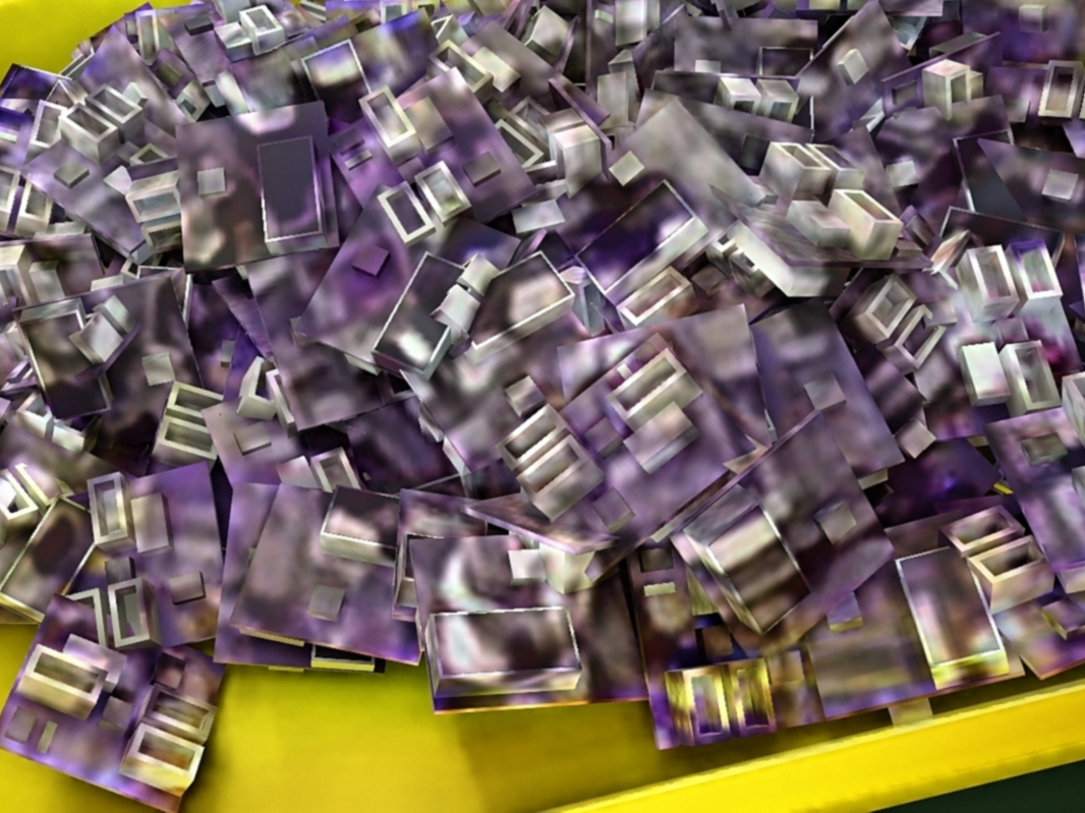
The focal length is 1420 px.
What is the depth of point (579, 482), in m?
0.195
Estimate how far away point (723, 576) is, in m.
0.182
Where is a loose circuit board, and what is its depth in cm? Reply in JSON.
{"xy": [275, 168], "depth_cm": 23.3}
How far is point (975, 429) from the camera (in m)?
0.214
